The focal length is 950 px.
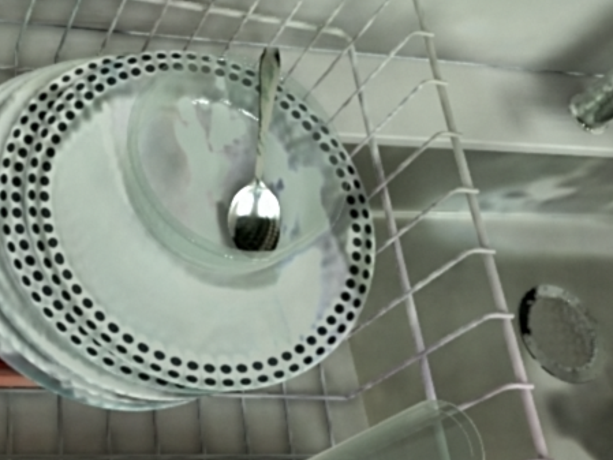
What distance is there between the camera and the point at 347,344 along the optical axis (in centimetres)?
79.7

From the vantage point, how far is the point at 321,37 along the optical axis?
0.912 meters

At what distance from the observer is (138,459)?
66.9 centimetres

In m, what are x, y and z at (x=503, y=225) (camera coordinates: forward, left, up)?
(1.133, -0.220, 0.007)

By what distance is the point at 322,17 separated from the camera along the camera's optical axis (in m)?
0.881

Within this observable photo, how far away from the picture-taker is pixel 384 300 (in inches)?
39.88

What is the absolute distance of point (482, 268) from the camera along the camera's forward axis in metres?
1.092

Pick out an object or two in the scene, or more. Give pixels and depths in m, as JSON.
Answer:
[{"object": "dinner plate", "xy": [34, 288], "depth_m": 0.600}, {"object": "tall drinking glass", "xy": [423, 453], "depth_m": 0.567}]

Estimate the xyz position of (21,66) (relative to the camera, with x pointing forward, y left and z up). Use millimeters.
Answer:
(767, 239, 137)

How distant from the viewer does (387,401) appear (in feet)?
3.154

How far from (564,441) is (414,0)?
20.42 inches

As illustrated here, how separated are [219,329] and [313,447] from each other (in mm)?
146

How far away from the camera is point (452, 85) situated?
992 millimetres
